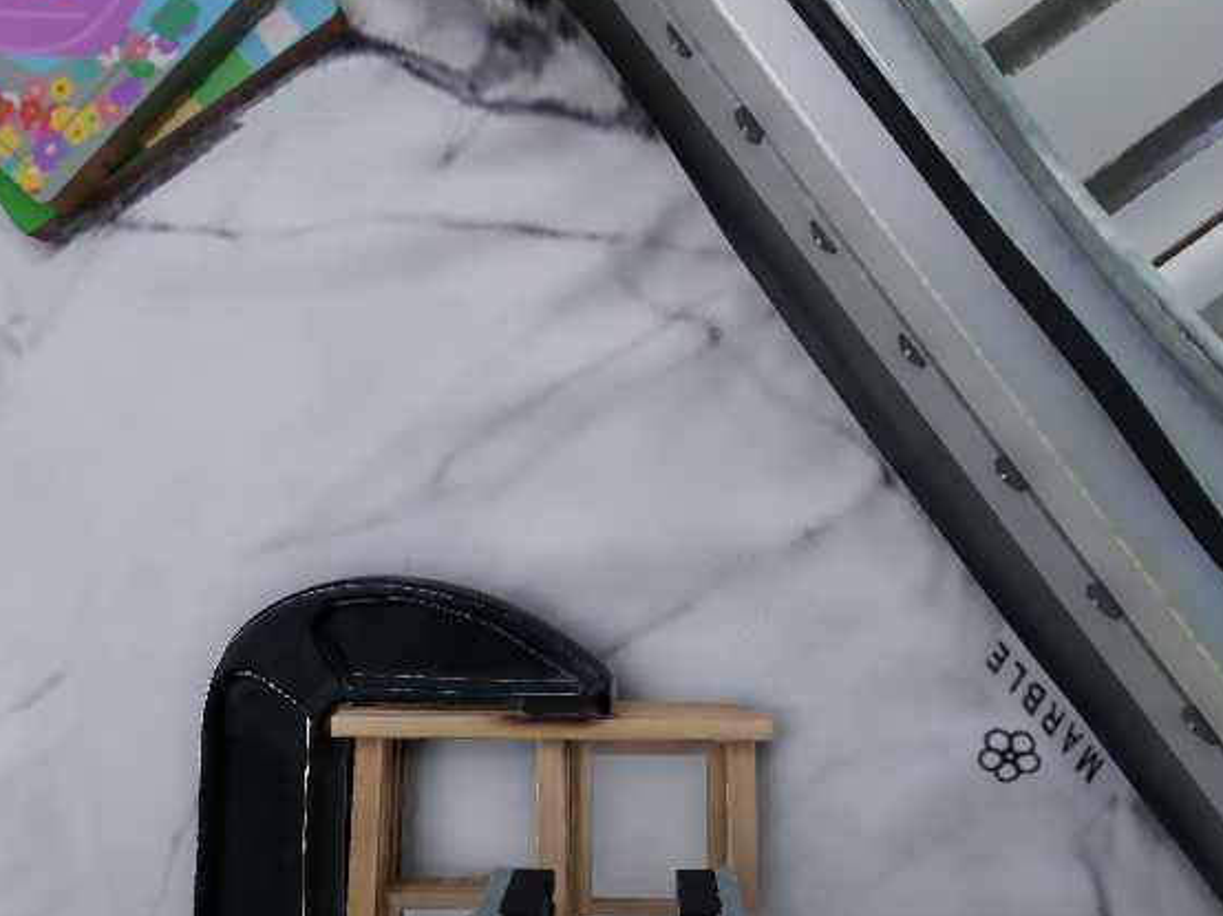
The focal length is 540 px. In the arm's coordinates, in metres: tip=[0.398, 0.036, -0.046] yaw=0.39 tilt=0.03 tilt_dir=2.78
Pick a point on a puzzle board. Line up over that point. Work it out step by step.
Puzzle board: pixel (254, 58)
Spot straight below the gripper: (627, 791)
Gap right in the picture ≈ -0.136 m
Gap up in the picture ≈ 0.263 m
Picture right, in the arm's axes = (cos(yaw), sin(yaw)) = (cos(0.39), sin(0.39)) = (0.925, 0.380)
Picture up, in the arm's axes = (-sin(yaw), cos(yaw)) = (-0.380, 0.925)
Move = gap right * picture right + gap up * picture up = -0.136 * (0.925, 0.380) + 0.263 * (-0.380, 0.925) = (-0.226, 0.192) m
Goal = tip + move = (0.398, 0.036) + (-0.226, 0.192) = (0.172, 0.228) m
Length of the move = sqrt((-0.226)^2 + 0.192^2) = 0.297 m
Lined up already (within 0.02 m)? 0.297 >= 0.02, so no
